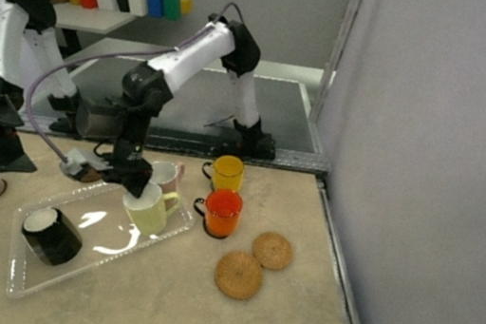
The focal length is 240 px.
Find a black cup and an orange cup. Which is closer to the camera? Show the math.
Black cup: at (52, 238), depth: about 48.2 cm
Orange cup: at (224, 219), depth: about 57.2 cm
Compare the depths: 48.2 < 57.2
Answer: black cup
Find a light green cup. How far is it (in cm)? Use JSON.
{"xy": [145, 211], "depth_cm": 52.5}
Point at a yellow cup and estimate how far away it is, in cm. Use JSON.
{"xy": [233, 177], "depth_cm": 67.3}
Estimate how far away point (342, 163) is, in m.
0.779
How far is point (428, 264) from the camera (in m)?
0.398
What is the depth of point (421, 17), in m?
0.495
